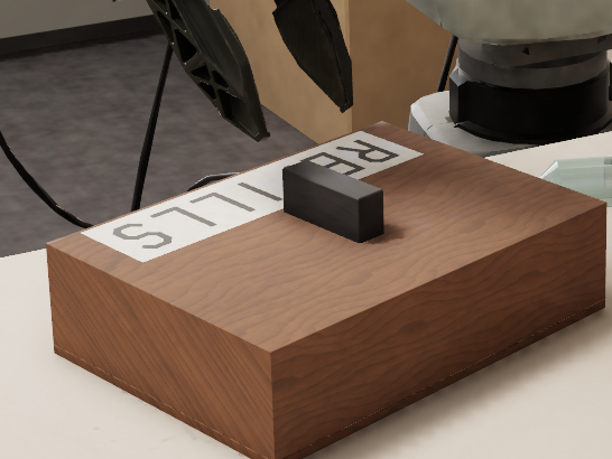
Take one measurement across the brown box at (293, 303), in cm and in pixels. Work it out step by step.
Real span ~ 20.4 cm
Opposite edges: (106, 372), (590, 196)
Apparent span = sqrt((590 - 106)**2 + (372 - 196)**2) = 515 px
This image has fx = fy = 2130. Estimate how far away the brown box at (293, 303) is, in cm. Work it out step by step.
Distance = focal length * real span / apparent span = 2130 * 20.4 / 515 = 84.4 cm
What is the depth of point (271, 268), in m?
0.809
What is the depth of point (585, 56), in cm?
118.1
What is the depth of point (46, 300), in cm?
89.0
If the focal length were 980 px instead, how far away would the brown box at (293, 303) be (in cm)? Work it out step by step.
Distance = focal length * real span / apparent span = 980 * 20.4 / 515 = 38.8 cm
